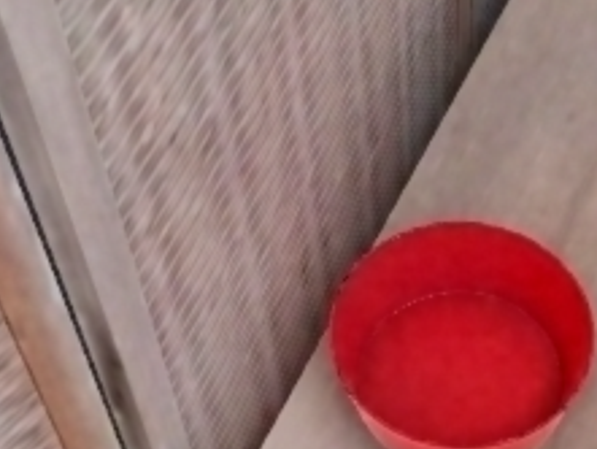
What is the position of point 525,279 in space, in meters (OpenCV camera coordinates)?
(0.107, 0.026, 0.654)

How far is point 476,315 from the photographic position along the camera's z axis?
0.67m

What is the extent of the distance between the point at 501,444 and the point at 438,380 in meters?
0.07

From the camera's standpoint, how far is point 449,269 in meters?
0.67

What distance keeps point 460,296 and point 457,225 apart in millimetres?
44

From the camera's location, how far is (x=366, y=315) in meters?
0.66

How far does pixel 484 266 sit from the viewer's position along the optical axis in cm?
66.2

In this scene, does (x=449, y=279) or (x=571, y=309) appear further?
(x=449, y=279)

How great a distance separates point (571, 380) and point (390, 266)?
0.10m

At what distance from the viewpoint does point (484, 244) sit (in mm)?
652

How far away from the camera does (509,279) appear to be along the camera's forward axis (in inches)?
26.01

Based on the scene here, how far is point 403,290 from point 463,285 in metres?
0.03

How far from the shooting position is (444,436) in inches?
24.88

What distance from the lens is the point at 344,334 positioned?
0.64 metres

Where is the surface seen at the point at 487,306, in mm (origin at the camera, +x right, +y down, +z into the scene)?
(92, 40, 670)
